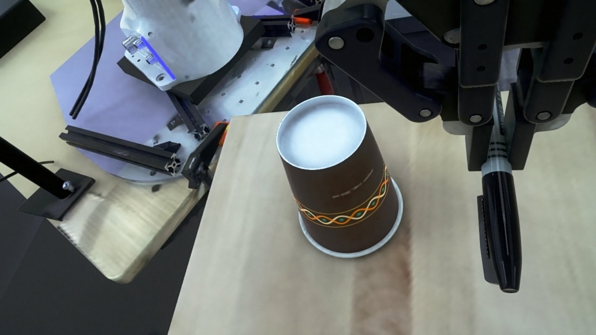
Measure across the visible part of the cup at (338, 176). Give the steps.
Physical size ~ 6.8 cm
Endpoints: (293, 197), (382, 156)
Apparent size = sqrt((382 - 293)**2 + (197 - 156)**2) = 98 px
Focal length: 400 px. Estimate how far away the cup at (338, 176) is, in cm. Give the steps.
Depth = focal length * physical size / apparent size = 400 * 6.8 / 98 = 27.8 cm
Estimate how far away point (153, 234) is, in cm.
52.4
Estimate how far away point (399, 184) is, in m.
0.34
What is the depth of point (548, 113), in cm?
14.5
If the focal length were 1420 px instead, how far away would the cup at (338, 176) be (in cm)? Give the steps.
Depth = focal length * physical size / apparent size = 1420 * 6.8 / 98 = 98.5 cm
